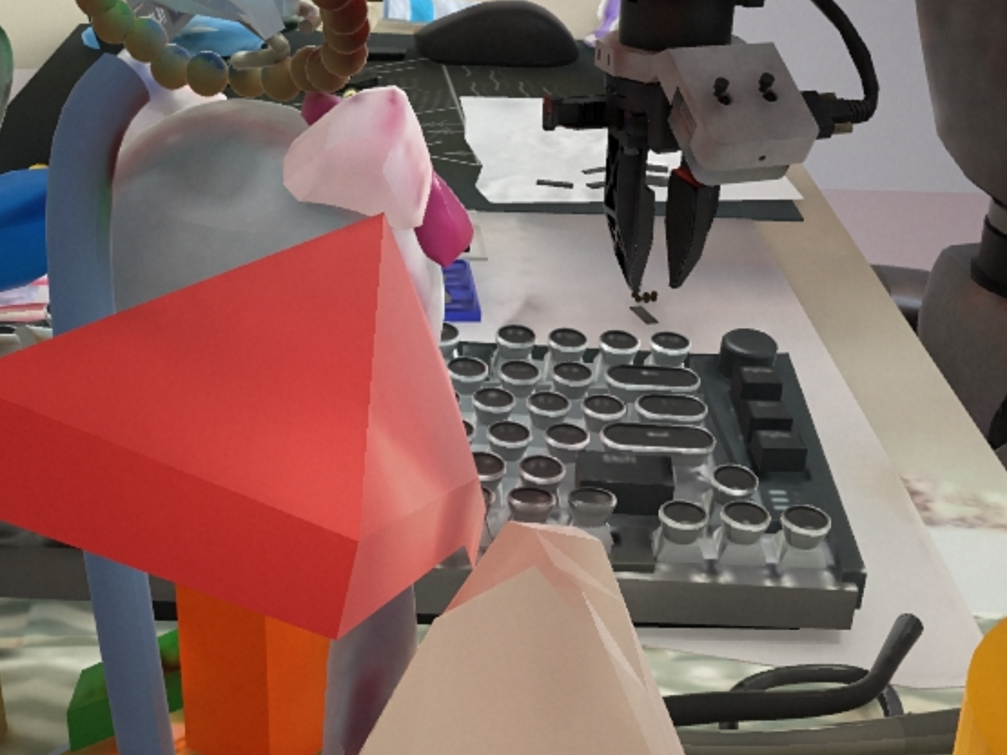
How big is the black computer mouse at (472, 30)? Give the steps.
Physical size: about 11.0 cm
Endpoints: (419, 30), (567, 30)
Size in the image = 567 - 419 = 148 px
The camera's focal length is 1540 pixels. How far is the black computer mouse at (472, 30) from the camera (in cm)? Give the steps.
Distance from the camera = focal length * physical size / size in the image = 1540 * 11.0 / 148 = 114.5 cm
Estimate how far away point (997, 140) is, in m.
0.759
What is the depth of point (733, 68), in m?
0.628
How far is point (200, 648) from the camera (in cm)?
39.7
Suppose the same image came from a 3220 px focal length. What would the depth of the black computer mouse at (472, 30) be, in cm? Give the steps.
Distance from the camera = focal length * physical size / size in the image = 3220 * 11.0 / 148 = 239.3 cm
